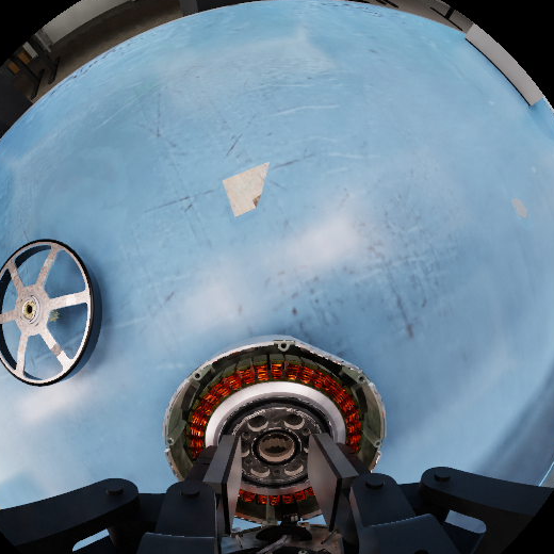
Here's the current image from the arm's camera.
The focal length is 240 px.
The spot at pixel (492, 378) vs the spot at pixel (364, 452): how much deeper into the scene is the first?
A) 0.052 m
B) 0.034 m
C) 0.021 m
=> B
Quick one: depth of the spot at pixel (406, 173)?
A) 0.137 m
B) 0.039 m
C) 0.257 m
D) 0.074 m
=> A
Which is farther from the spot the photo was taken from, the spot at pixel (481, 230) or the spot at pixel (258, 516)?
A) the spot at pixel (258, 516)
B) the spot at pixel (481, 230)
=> B
